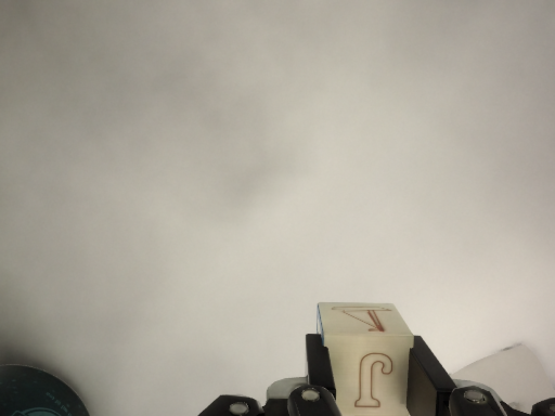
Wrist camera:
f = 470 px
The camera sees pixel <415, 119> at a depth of 26 cm.
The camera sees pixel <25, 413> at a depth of 25 cm.
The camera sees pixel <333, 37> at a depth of 25 cm.
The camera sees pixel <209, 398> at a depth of 29 cm.
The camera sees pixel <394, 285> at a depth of 28 cm.
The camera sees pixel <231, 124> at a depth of 26 cm.
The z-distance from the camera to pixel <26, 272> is 28 cm.
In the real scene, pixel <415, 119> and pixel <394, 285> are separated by 10 cm, point to point.
